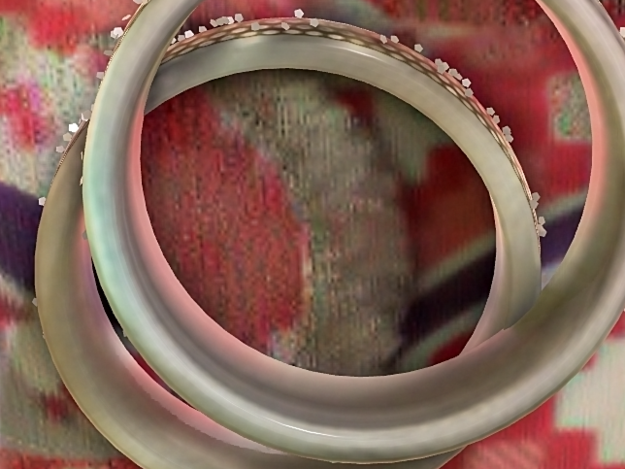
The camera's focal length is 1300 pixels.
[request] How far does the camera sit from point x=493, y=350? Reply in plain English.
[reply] Relative to the camera, point x=493, y=350 sits at a depth of 16.3 cm.
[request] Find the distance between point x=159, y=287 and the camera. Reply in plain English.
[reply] Seen from the camera, point x=159, y=287 lies at a depth of 15.6 cm.
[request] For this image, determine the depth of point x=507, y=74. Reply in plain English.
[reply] The estimated depth of point x=507, y=74 from the camera is 17.6 cm.
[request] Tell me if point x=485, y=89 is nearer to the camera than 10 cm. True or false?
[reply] false
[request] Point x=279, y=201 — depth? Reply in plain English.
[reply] The camera is separated from point x=279, y=201 by 18.1 cm.
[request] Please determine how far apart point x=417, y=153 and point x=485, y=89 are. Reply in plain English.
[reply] Point x=417, y=153 and point x=485, y=89 are 1.3 cm apart.
